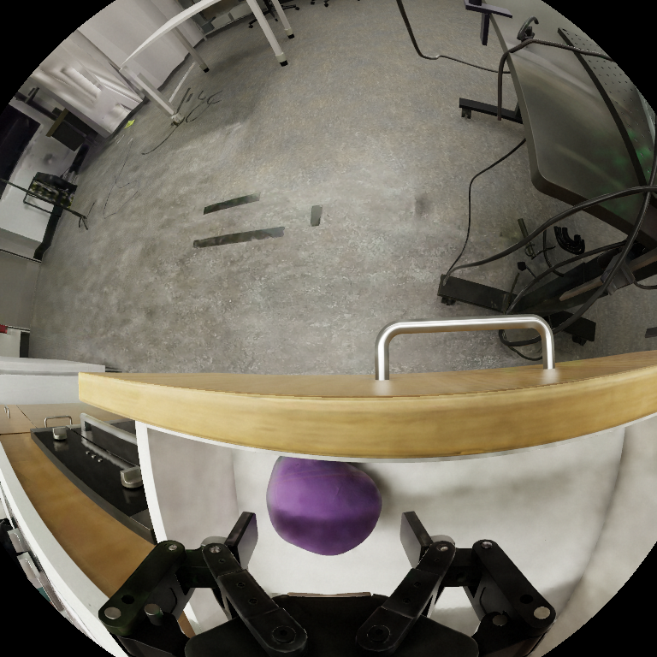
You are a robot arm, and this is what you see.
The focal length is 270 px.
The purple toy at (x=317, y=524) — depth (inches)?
5.1 inches

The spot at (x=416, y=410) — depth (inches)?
2.7 inches

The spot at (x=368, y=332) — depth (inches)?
35.8 inches

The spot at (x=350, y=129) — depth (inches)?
41.0 inches

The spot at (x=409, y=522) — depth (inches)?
4.3 inches

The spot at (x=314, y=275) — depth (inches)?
38.8 inches

